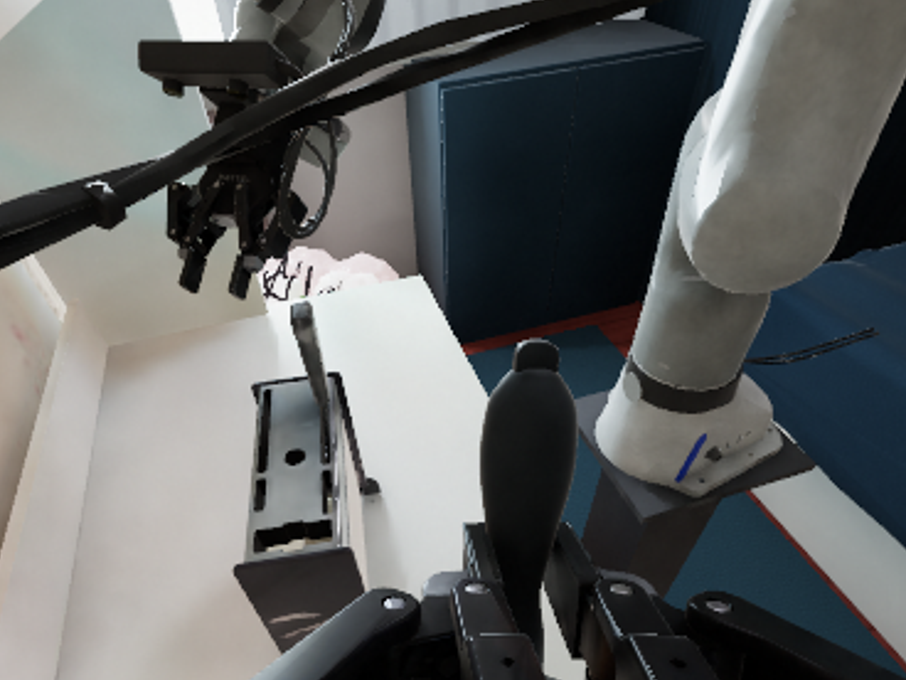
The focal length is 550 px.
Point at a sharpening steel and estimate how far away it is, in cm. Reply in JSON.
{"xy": [515, 425], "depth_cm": 13.7}
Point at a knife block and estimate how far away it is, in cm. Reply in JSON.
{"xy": [291, 471], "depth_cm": 45.7}
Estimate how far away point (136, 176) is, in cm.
9.9
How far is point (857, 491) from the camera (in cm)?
120.1
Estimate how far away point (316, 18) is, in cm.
46.5
